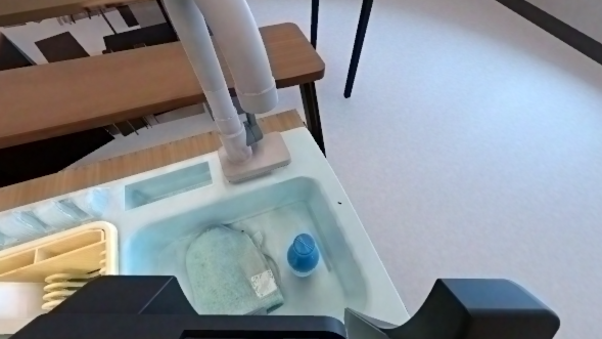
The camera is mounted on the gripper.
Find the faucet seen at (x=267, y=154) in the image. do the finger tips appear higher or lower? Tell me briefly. In the image, the finger tips appear lower than the faucet seen at (x=267, y=154).
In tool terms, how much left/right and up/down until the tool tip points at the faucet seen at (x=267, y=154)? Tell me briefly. I'd say 1.8 in to the left and 3.4 in up.
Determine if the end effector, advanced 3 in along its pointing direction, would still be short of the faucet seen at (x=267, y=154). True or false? True
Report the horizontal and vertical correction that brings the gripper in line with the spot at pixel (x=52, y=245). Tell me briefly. Move 9.5 in to the left and 0.6 in up.
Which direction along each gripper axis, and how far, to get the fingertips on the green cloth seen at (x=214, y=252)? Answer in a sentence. The gripper should go 4.2 in to the left, 0.8 in down and 3.8 in forward.
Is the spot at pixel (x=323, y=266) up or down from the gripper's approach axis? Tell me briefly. Move down.
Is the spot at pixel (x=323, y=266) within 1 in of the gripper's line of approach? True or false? False
